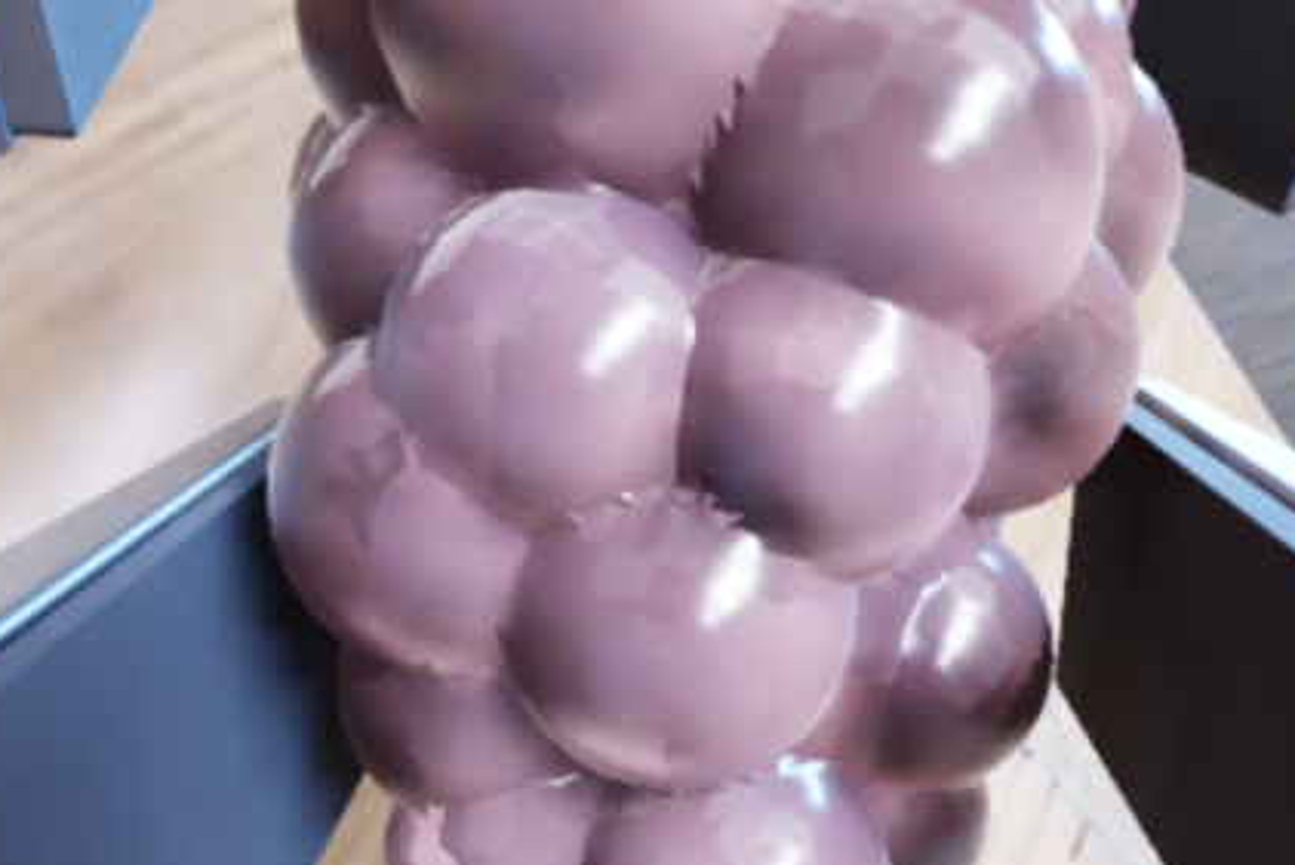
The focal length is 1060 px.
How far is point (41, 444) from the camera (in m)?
0.171
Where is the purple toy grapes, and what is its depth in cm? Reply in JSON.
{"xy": [625, 703], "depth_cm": 5.4}
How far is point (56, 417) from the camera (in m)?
0.173
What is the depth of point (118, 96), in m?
0.188
